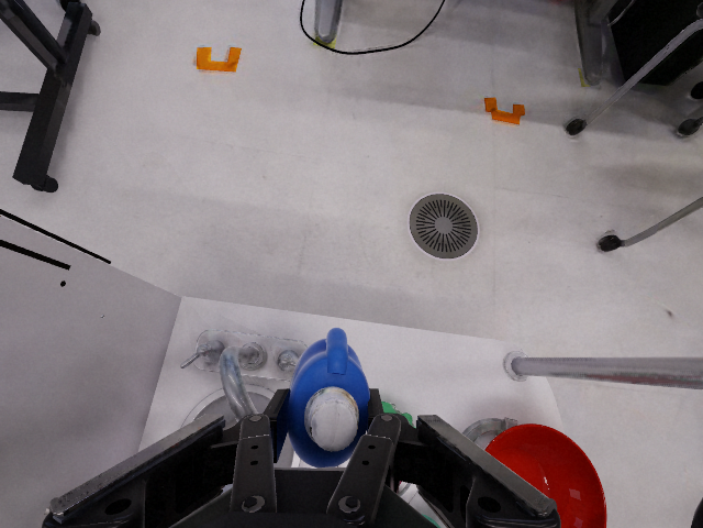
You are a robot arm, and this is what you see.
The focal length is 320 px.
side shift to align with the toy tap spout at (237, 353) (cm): 11 to the left
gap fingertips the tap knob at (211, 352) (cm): 28
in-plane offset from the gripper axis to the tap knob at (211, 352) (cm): 16 to the left, 3 down
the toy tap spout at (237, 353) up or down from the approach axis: down
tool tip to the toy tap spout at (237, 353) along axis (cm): 15
